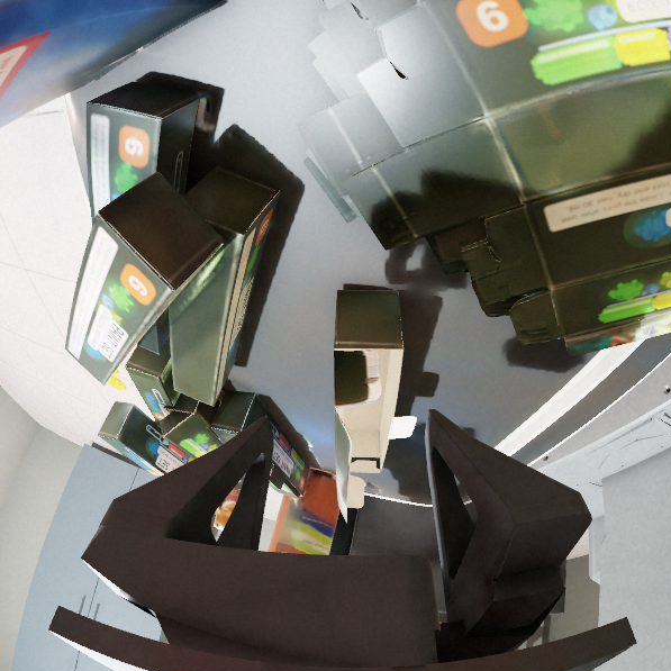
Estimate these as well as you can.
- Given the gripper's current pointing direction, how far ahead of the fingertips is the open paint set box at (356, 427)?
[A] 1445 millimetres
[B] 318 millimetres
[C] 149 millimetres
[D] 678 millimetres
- [C]
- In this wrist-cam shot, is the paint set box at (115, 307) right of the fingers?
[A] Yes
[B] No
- [B]
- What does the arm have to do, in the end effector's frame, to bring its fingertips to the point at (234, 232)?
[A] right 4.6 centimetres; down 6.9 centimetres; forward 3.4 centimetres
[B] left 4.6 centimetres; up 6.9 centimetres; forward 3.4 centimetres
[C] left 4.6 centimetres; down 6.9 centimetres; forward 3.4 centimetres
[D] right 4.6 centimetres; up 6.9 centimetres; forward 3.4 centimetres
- [B]
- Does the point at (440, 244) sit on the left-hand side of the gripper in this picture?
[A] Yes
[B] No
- [B]
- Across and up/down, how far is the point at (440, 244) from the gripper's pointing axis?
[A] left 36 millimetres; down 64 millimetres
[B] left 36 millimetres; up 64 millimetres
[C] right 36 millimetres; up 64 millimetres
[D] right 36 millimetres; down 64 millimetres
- [C]
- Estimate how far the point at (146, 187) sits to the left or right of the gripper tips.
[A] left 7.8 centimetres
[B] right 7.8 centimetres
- [A]
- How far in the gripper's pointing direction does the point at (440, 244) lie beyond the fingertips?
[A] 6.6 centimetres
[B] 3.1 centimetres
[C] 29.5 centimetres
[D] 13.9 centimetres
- [B]
